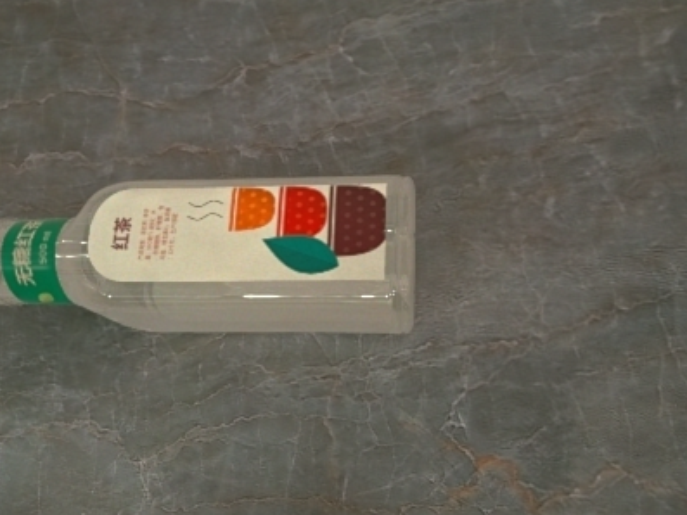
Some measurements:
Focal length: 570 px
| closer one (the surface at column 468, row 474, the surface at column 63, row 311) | The surface at column 468, row 474. |
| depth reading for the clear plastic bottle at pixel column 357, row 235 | 21.1 cm. |
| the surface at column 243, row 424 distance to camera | 25.2 cm. |
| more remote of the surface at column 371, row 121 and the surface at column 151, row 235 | The surface at column 371, row 121. |
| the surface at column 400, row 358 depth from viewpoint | 25.5 cm. |
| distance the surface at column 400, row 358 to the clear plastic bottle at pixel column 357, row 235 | 7.2 cm. |
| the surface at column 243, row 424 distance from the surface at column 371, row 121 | 16.1 cm. |
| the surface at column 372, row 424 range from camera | 24.7 cm. |
